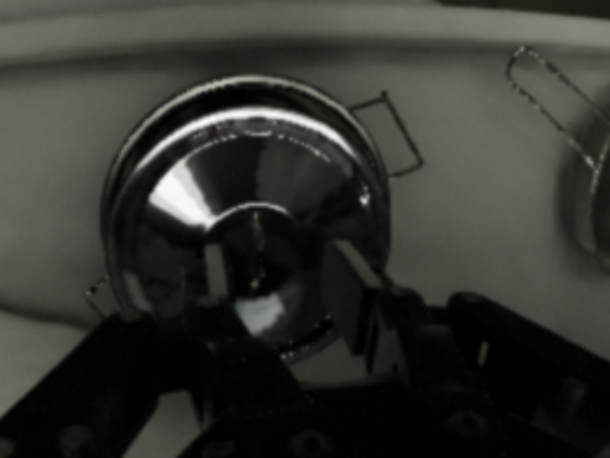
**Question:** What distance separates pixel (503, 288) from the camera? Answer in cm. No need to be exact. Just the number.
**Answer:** 26

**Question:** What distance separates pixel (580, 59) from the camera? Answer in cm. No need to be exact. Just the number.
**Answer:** 23

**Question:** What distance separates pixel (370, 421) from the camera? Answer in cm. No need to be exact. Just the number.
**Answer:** 9

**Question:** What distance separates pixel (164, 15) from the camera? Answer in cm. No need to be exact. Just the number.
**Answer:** 15

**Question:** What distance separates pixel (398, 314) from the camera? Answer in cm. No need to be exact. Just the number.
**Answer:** 12

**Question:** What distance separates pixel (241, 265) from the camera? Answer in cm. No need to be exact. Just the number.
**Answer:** 17

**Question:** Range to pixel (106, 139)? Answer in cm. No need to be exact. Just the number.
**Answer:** 18

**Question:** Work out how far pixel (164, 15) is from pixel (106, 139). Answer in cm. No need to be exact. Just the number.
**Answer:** 6

